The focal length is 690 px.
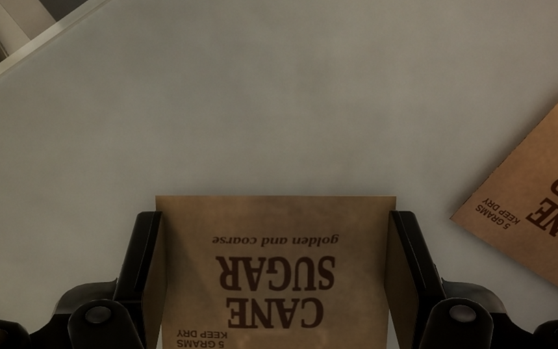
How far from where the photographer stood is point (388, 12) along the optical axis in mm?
187

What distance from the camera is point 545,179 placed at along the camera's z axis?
0.676ft

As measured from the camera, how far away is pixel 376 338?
18.5 cm

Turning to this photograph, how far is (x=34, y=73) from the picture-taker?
7.66 inches

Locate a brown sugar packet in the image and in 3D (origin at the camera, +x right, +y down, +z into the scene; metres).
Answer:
(329, 248), at (0.013, 0.019, 0.175)

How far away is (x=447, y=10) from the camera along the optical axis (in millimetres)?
187

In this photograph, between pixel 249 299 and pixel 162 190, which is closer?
pixel 249 299

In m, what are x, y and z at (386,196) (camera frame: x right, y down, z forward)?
(0.027, 0.006, 0.173)

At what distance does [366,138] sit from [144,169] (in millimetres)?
68

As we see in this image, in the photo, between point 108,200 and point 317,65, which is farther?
point 108,200

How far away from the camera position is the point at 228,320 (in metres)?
0.180

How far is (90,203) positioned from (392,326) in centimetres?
11.1

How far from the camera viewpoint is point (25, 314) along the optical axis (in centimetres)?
23.7

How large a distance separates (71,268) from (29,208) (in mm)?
26

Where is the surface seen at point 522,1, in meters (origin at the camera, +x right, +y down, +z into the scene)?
(0.065, -0.046, 0.186)

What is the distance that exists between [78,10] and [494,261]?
0.155 m

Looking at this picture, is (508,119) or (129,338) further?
(508,119)

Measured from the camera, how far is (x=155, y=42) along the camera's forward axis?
0.625 feet
